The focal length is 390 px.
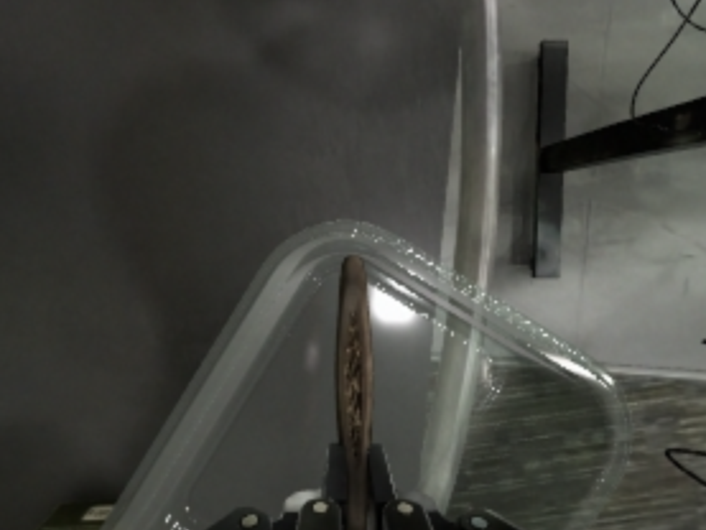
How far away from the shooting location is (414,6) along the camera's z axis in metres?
0.161

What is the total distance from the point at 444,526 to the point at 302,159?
0.139 meters

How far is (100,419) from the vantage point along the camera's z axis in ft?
0.590

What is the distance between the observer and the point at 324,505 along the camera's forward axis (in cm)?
11.5

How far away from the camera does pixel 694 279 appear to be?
1.107 metres

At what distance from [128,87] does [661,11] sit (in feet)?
4.463

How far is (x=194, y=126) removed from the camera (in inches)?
6.43

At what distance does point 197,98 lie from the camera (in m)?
0.162

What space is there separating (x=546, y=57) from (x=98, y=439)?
1.140 m

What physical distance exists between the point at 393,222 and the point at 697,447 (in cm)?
145.4

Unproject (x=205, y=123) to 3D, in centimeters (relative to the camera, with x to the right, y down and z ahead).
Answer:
(-6.6, -6.4, 16.4)

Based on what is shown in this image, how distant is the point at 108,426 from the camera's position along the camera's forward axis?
18.0 centimetres

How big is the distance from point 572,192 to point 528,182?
11.9 centimetres

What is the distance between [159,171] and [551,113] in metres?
1.045

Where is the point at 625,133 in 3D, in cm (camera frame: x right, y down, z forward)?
(47.8, -24.1, 69.9)

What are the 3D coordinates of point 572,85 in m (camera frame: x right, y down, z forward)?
(0.567, -0.481, 1.014)

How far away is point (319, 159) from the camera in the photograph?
0.553ft

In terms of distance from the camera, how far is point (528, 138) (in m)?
1.027
